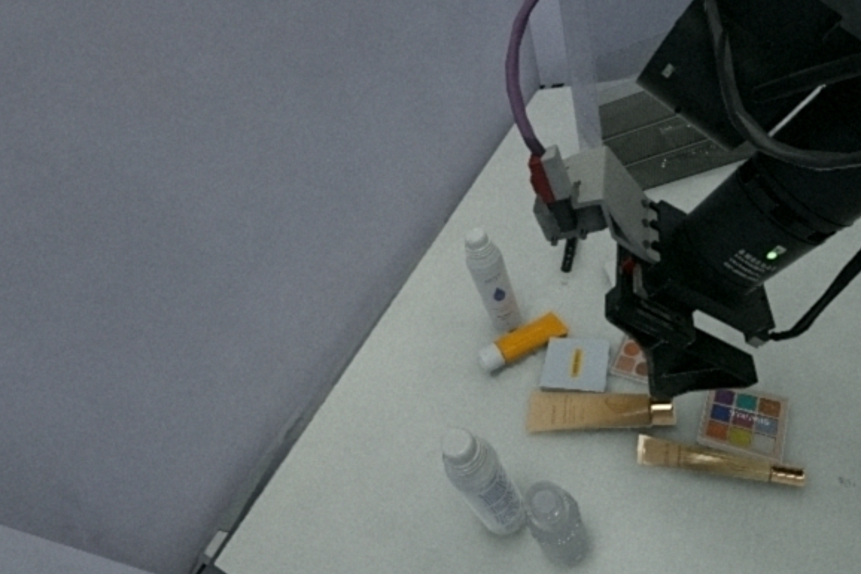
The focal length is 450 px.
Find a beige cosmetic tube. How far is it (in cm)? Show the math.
Pixel: (560, 416)
Edges: (529, 411), (650, 411)
Span in the image = 650 − 529 = 121 px
Actual span ≈ 13.0 cm
Depth = focal length × actual span ÷ span in the image = 450 × 13.0 ÷ 121 = 48.3 cm
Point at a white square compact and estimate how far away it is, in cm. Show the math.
Pixel: (590, 361)
Edges: (543, 364), (607, 366)
Span in the image = √((607 − 543)² + (366 − 364)²) = 64 px
Actual span ≈ 7.2 cm
Depth = focal length × actual span ÷ span in the image = 450 × 7.2 ÷ 64 = 50.6 cm
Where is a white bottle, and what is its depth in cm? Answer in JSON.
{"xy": [492, 482], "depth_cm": 35.9}
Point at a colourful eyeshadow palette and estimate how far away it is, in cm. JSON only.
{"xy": [739, 416], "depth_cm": 42.4}
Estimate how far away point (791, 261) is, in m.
0.232
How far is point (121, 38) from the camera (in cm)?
39.5
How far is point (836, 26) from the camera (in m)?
0.164
